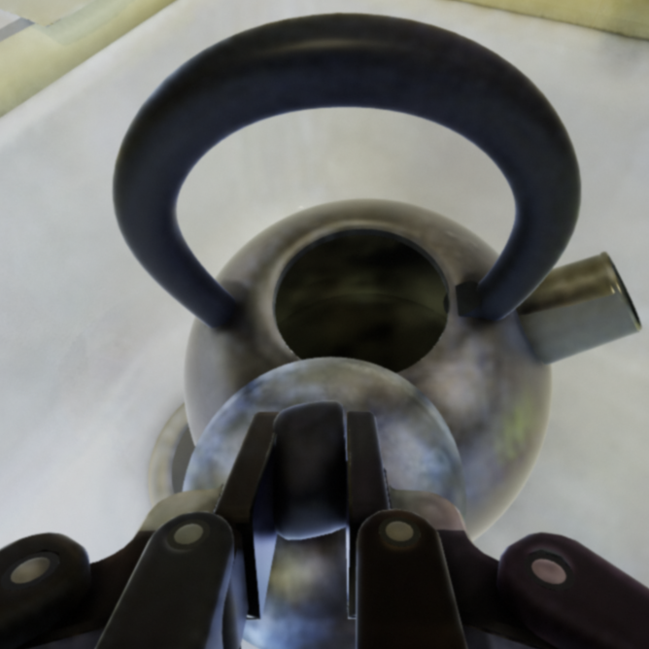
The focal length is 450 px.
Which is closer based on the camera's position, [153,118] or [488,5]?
[153,118]

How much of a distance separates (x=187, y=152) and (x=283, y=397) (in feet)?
0.235

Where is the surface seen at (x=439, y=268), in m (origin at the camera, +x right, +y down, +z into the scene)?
(0.048, -0.023, 0.185)

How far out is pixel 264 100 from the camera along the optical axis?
0.098 m

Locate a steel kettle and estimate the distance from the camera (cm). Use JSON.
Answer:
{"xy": [480, 299], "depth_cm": 16.8}

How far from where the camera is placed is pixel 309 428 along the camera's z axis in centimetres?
9.6

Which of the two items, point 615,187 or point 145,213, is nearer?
point 145,213

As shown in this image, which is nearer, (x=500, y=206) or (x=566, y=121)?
(x=566, y=121)

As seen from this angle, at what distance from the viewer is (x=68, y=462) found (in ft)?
0.956

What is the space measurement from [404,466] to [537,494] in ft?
0.595

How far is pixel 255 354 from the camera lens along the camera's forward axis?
173 mm

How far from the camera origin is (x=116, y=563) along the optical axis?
0.223 feet

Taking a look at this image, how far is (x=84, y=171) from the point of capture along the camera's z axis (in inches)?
9.68

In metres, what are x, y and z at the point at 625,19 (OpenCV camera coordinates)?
(0.147, -0.149, 0.210)

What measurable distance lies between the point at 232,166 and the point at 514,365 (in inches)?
10.14

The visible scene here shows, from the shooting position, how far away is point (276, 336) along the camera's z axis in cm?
17.4

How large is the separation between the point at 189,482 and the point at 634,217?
0.277m

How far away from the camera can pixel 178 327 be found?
335 millimetres
